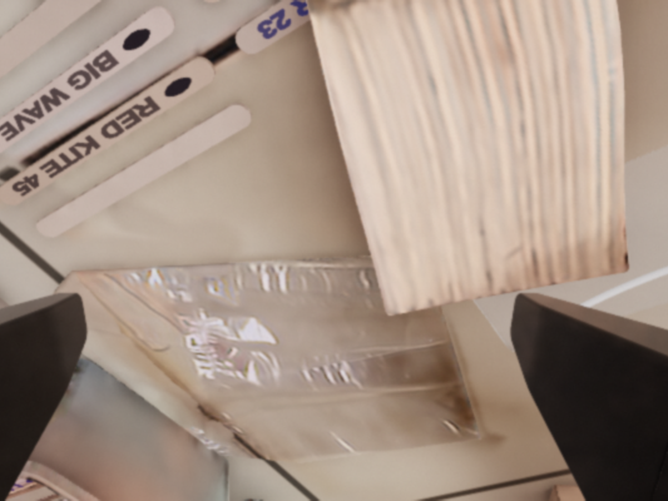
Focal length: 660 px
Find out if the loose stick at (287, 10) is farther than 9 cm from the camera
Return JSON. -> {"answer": true}
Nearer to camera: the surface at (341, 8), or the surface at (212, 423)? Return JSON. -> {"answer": "surface at (341, 8)"}
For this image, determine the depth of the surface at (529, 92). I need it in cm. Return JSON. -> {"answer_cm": 18.8}
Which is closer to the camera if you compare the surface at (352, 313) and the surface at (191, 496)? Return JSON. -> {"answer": "surface at (352, 313)"}
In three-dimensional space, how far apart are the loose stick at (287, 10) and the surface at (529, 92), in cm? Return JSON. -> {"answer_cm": 7.9}
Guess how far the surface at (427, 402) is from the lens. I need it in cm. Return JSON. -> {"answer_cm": 34.7}
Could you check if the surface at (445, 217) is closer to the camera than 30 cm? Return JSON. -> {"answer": true}
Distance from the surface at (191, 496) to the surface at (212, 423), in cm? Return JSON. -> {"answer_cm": 4.0}
